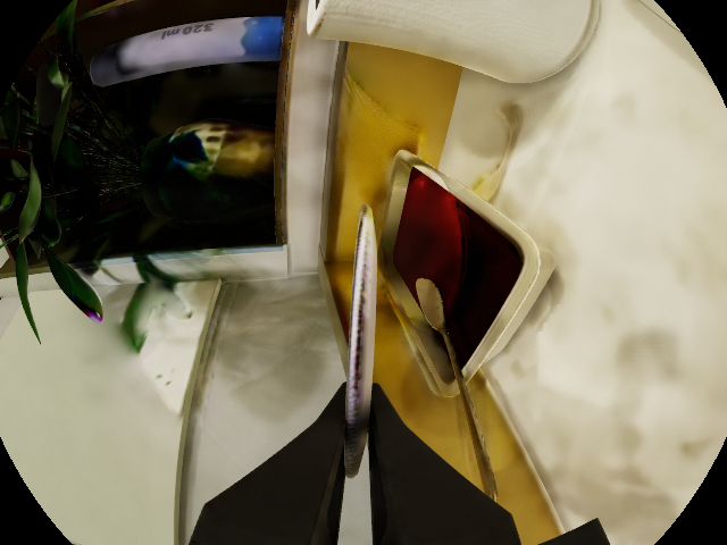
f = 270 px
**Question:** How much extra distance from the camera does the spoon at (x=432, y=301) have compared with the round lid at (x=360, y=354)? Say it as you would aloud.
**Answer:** sixteen centimetres

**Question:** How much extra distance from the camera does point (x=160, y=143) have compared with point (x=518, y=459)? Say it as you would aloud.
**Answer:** eight centimetres

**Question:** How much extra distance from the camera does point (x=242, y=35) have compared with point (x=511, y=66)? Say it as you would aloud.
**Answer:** six centimetres

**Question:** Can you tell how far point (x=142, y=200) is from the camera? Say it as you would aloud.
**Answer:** thirty-nine centimetres

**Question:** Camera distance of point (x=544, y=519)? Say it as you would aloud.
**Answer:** twelve centimetres

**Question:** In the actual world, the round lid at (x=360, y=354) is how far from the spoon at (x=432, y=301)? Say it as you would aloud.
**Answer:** seventeen centimetres

